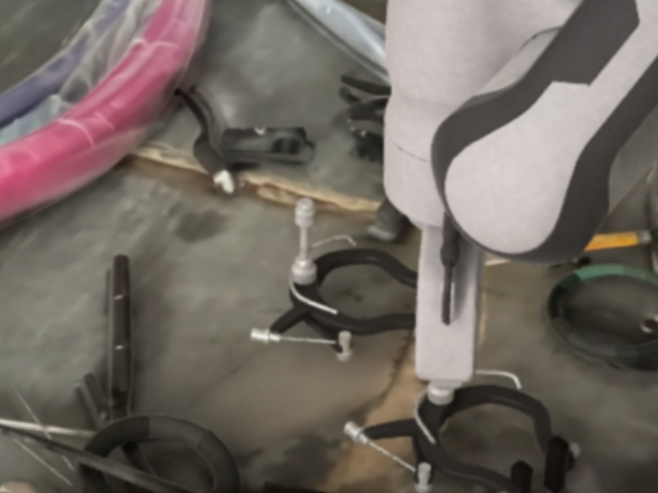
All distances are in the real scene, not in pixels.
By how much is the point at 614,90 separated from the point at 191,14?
29.56 inches

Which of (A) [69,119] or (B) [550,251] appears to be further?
(A) [69,119]

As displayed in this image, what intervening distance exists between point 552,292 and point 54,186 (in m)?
0.373

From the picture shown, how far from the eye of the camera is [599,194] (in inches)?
46.09

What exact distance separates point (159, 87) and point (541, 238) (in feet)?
2.092

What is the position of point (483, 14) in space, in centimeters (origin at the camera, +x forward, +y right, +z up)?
(124.7, 8.5, 12.7)

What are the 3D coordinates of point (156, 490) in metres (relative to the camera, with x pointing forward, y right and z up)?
(1.411, -0.107, -0.151)

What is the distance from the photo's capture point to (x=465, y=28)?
125.1cm

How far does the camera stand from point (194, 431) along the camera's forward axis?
4.799 feet

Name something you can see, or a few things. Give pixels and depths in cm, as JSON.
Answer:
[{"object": "black cable coil", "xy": [122, 426], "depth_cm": 145.4}]

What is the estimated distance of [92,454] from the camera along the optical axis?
4.650 feet

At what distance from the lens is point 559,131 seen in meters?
1.152

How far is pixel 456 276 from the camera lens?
1304 mm

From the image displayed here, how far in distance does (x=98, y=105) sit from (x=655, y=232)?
0.427 metres

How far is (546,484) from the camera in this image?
4.765ft

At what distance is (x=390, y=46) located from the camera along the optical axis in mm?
1291

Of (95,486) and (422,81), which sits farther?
(95,486)

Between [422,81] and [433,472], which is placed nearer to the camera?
[422,81]
